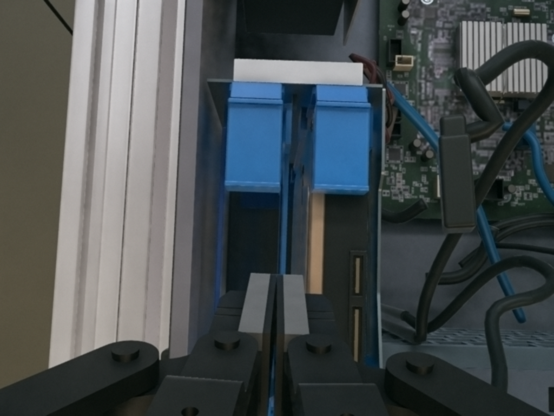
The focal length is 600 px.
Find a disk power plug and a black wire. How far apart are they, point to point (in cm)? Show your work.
Disk power plug: pixel (456, 147), depth ~ 14.2 cm
Black wire: pixel (513, 300), depth ~ 18.2 cm
Difference in the image plane ~ 5.2 cm
Depth difference = 18.2 - 14.2 = 4.0 cm
Distance = sqrt(difference in the image plane**2 + depth difference**2) = sqrt(5.2**2 + 4.0**2) = 6.6 cm
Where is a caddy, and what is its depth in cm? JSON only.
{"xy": [249, 159], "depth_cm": 19.5}
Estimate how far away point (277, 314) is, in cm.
13.0
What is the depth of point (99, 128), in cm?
38.1
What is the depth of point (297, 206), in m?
0.276
